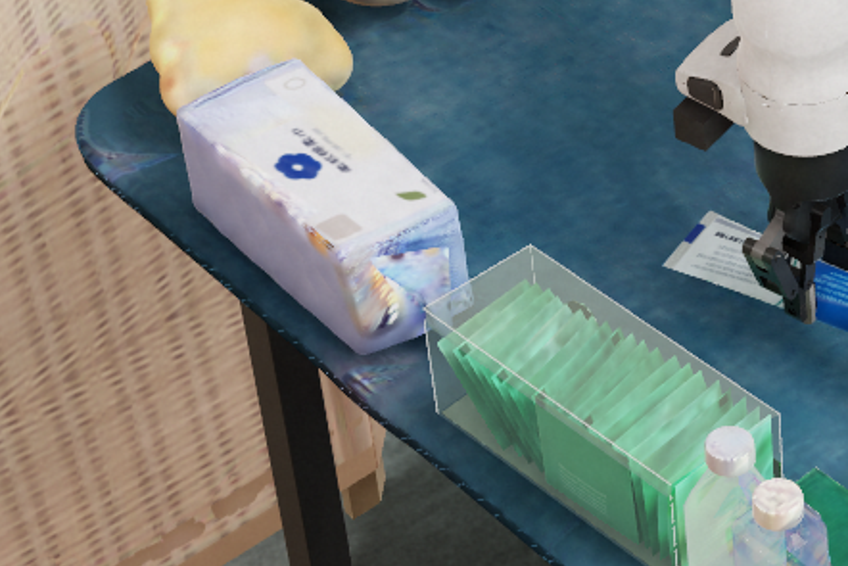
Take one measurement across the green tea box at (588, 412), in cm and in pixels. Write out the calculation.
Actual size ~ 13.6 cm
Endpoints: (535, 485), (651, 326)
Apparent size = sqrt((651 - 535)**2 + (485 - 326)**2) = 197 px
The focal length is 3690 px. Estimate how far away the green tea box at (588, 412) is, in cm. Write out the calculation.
Distance from the camera = focal length * actual size / apparent size = 3690 * 13.6 / 197 = 254.7 cm
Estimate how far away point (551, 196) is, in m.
2.729
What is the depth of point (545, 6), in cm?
288.8
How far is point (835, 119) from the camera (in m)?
2.374
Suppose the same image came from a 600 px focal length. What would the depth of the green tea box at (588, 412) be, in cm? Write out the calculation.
Distance from the camera = focal length * actual size / apparent size = 600 * 13.6 / 197 = 41.4 cm
